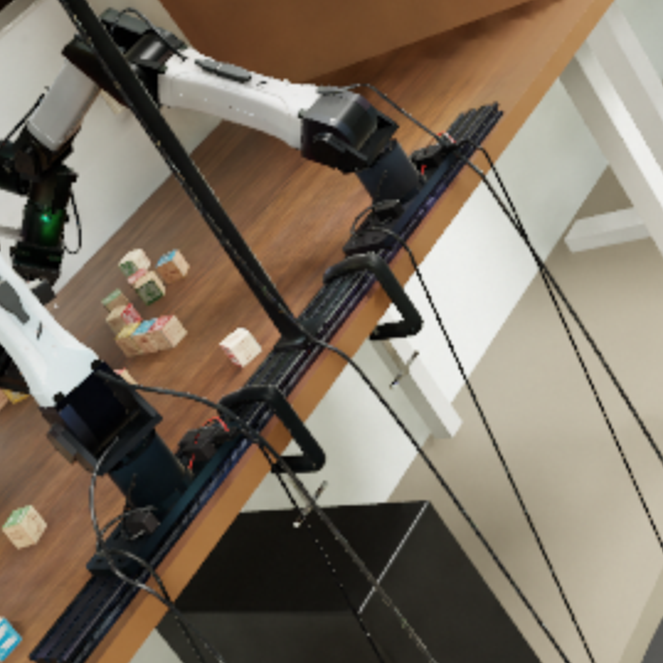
the surface at (213, 464) camera range: 4.8 feet
the surface at (264, 173) minus the surface at (299, 585) depth: 1.1 feet
the surface at (449, 126) camera range: 6.1 feet
